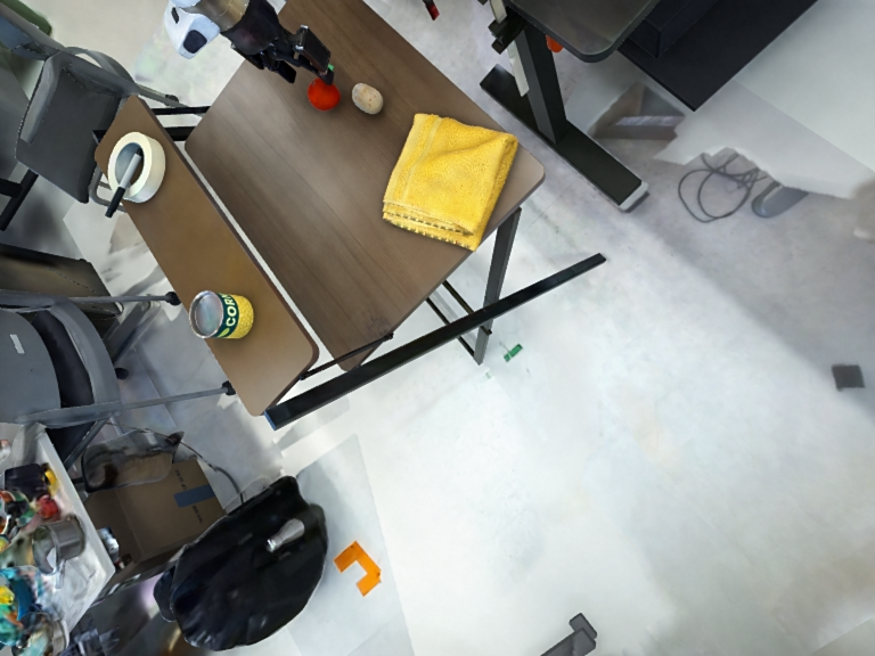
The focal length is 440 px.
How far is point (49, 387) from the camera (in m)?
1.270
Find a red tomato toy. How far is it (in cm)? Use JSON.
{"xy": [319, 92], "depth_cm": 73.9}
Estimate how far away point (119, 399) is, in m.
1.385
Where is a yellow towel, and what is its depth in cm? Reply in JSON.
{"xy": [456, 196], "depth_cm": 66.3}
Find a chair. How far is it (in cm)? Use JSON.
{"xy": [67, 360], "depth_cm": 141.0}
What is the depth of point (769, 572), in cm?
106.3
